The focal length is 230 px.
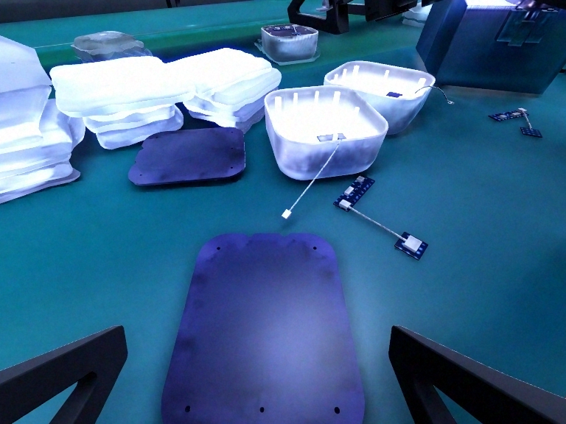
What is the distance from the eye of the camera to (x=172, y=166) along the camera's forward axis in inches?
7.65

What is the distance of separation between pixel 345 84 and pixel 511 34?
188 mm

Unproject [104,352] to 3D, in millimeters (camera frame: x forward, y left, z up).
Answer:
(72, 59, -46)

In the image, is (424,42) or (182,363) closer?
(182,363)

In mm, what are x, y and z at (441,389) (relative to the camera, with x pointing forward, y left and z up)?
(63, -41, -47)

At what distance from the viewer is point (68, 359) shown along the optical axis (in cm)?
5.9

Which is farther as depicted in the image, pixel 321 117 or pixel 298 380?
pixel 321 117

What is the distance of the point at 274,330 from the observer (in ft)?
0.36

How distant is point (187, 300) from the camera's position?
0.12m

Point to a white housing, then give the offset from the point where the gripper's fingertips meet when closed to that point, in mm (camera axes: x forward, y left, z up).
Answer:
[340, 145], offset (82, -50, 97)

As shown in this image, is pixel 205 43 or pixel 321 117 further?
pixel 205 43

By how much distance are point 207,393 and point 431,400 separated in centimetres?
8.2

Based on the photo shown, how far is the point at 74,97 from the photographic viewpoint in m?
0.18

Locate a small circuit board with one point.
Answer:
[518,114]

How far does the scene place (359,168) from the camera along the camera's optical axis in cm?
19.1

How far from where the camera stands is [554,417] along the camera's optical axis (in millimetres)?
41

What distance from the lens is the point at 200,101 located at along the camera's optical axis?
0.24 m

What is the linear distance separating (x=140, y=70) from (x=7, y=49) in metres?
0.10

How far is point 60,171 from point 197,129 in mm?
122
